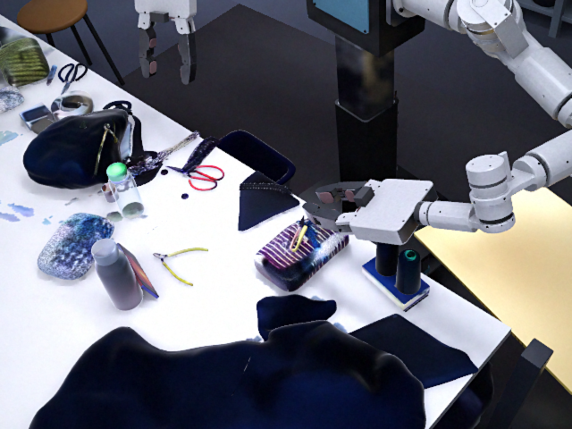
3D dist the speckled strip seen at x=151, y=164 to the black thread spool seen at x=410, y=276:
0.87 meters
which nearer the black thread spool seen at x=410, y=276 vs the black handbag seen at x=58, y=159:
the black thread spool
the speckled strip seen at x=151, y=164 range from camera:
1.98 meters
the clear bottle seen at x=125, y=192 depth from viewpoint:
1.77 meters
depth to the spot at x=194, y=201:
1.87 meters
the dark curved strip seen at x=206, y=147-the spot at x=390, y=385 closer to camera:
the spot at x=390, y=385
